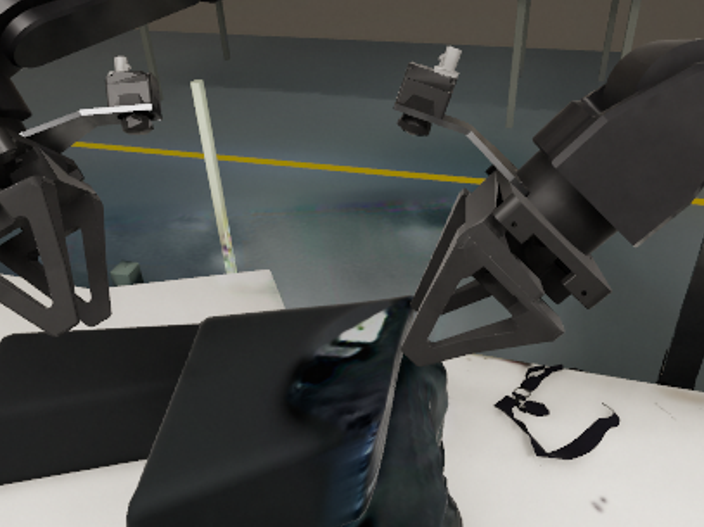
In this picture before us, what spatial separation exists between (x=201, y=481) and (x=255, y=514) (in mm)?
42

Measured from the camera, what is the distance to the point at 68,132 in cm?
34.6

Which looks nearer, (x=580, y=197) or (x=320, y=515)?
(x=580, y=197)

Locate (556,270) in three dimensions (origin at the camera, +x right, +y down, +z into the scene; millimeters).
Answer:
(102, 3, 293)

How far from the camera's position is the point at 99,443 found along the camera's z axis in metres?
0.60

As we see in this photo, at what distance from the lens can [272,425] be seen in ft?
1.08

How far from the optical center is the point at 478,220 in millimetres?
275

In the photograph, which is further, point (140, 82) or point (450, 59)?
point (140, 82)

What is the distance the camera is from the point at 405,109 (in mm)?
288

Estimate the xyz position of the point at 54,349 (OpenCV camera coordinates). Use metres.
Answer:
(-0.307, 0.088, 0.634)

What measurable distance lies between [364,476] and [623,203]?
0.669 ft

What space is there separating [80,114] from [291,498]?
9.53 inches

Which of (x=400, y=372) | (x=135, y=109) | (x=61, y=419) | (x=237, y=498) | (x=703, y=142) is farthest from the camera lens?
(x=61, y=419)

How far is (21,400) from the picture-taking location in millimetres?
575

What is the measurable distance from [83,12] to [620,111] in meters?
0.30

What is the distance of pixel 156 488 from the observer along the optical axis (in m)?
0.30

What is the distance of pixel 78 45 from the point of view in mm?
371
